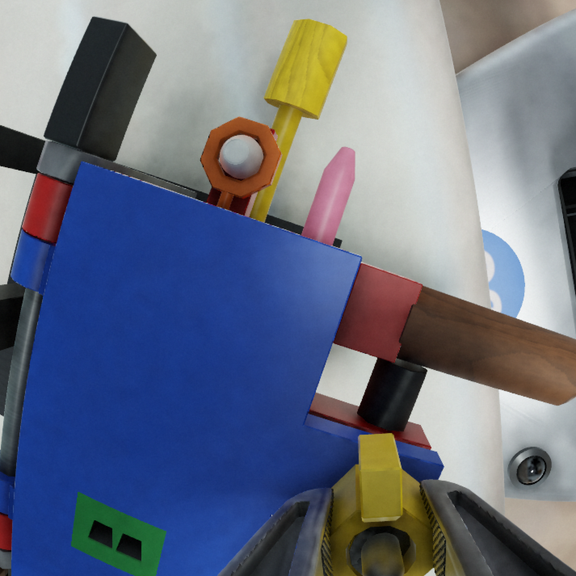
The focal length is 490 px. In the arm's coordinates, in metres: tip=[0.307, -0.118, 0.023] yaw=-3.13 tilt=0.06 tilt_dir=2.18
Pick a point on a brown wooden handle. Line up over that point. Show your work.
Brown wooden handle: pixel (387, 323)
Spot straight below the gripper: (369, 459)
Gap right in the image: about 0.006 m
Gap up in the image: about 0.034 m
Image right, in the arm's axes = (cos(yaw), sin(yaw)) = (cos(-3.13), sin(-3.13)) = (-1.000, -0.012)
Image up, in the arm's axes = (-sin(yaw), cos(yaw)) = (0.012, -1.000)
Move = gap right * image right + gap up * image up = 0.006 * (-1.000, -0.012) + 0.034 * (0.012, -1.000) = (-0.006, -0.034) m
New position = tip + move = (0.307, -0.118) + (-0.006, -0.034) = (0.301, -0.152) m
Distance to move = sqrt((-0.006)^2 + (-0.034)^2) = 0.035 m
Already lined up (within 0.02 m)? 0.035 >= 0.02, so no
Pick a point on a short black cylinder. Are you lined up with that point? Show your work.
Short black cylinder: pixel (407, 379)
Spot straight below the gripper: (369, 459)
Gap right in the image: about 0.010 m
Gap up in the image: about 0.019 m
Image right, in the arm's axes = (cos(yaw), sin(yaw)) = (cos(-3.13), sin(-3.13)) = (-1.000, -0.012)
Image up, in the arm's axes = (-sin(yaw), cos(yaw)) = (0.012, -1.000)
Move = gap right * image right + gap up * image up = 0.010 * (-1.000, -0.012) + 0.019 * (0.012, -1.000) = (-0.010, -0.019) m
New position = tip + move = (0.307, -0.118) + (-0.010, -0.019) = (0.297, -0.137) m
Distance to move = sqrt((-0.010)^2 + (-0.019)^2) = 0.021 m
Lined up (within 0.02 m)? 0.021 >= 0.02, so no
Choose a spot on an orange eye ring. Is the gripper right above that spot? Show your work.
Orange eye ring: pixel (227, 132)
Spot straight below the gripper: (369, 459)
Gap right in the image: about -0.029 m
Gap up in the image: about 0.080 m
Image right, in the arm's axes = (cos(yaw), sin(yaw)) = (cos(-3.13), sin(-3.13)) = (-1.000, -0.012)
Image up, in the arm's axes = (-sin(yaw), cos(yaw)) = (0.012, -1.000)
Move = gap right * image right + gap up * image up = -0.029 * (-1.000, -0.012) + 0.080 * (0.012, -1.000) = (0.030, -0.080) m
New position = tip + move = (0.307, -0.118) + (0.030, -0.080) = (0.337, -0.198) m
Distance to move = sqrt(0.030^2 + (-0.080)^2) = 0.085 m
Lined up (within 0.02 m)? 0.085 >= 0.02, so no
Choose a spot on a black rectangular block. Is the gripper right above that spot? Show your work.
Black rectangular block: pixel (101, 69)
Spot straight below the gripper: (369, 459)
Gap right in the image: about -0.058 m
Gap up in the image: about 0.098 m
Image right, in the arm's axes = (cos(yaw), sin(yaw)) = (cos(-3.13), sin(-3.13)) = (-1.000, -0.012)
Image up, in the arm's axes = (-sin(yaw), cos(yaw)) = (0.012, -1.000)
Move = gap right * image right + gap up * image up = -0.058 * (-1.000, -0.012) + 0.098 * (0.012, -1.000) = (0.059, -0.097) m
New position = tip + move = (0.307, -0.118) + (0.059, -0.097) = (0.366, -0.215) m
Distance to move = sqrt(0.059^2 + (-0.097)^2) = 0.114 m
Lined up (within 0.02 m)? 0.114 >= 0.02, so no
